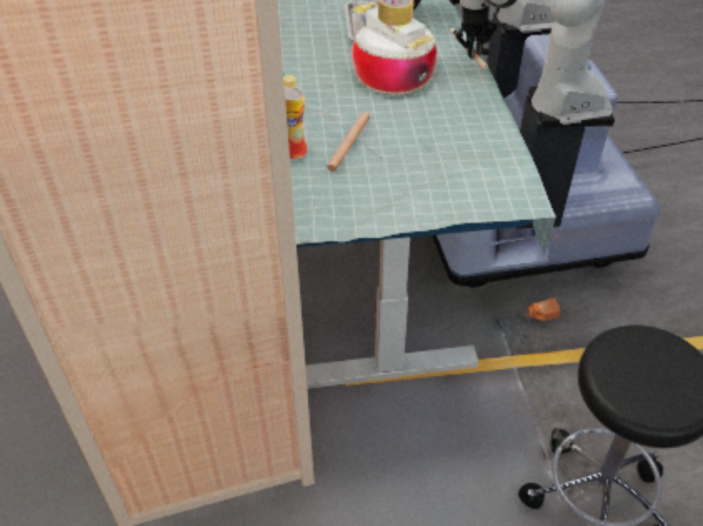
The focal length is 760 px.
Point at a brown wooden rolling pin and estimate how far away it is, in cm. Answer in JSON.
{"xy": [357, 130], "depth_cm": 197.8}
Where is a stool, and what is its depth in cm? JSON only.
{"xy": [632, 392], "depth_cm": 167.0}
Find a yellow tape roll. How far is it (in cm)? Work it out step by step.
Pixel: (392, 7)
Edge pixels: (378, 9), (412, 9)
Apparent size = 412 - 378 = 34 px
True size ≈ 9.2 cm
Depth = focal length × true size / apparent size = 760 × 9.2 / 34 = 205.6 cm
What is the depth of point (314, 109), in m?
2.072
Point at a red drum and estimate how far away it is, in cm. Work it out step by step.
Pixel: (388, 64)
Edge pixels: (353, 60), (436, 62)
Apparent size = √((436 - 353)² + (62 - 60)²) = 83 px
True size ≈ 23.0 cm
Depth = focal length × true size / apparent size = 760 × 23.0 / 83 = 210.6 cm
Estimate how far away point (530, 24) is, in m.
2.438
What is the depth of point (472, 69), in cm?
226.0
